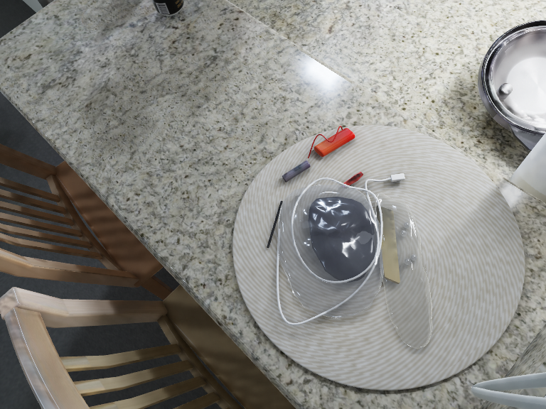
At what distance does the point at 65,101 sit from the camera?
898 mm

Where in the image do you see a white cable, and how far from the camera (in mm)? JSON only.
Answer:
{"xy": [396, 178], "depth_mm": 715}

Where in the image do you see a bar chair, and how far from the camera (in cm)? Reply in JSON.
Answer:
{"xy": [120, 244], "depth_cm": 111.9}

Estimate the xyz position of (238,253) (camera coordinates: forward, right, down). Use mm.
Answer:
(706, -56, 81)

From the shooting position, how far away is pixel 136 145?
829mm

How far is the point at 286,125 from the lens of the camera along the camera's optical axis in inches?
31.83

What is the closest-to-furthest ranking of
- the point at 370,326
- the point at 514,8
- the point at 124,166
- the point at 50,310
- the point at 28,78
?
the point at 370,326 → the point at 50,310 → the point at 124,166 → the point at 28,78 → the point at 514,8

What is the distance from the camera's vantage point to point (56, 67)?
943mm

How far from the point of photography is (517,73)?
862 mm

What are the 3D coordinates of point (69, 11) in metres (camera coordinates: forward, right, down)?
(1.018, -0.481, -0.457)

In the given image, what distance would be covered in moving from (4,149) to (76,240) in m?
0.296

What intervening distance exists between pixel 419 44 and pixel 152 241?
2.449 ft

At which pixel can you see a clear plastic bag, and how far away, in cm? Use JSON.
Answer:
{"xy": [322, 263], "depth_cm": 65.9}

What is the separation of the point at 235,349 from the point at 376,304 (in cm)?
44.3

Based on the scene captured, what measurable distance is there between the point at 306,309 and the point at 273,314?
0.051 metres

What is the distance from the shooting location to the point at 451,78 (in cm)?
95.0

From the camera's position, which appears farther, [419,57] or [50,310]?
[419,57]

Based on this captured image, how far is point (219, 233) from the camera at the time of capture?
0.731 meters

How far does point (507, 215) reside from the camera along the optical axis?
680mm

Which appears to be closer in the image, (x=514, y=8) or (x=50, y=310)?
(x=50, y=310)
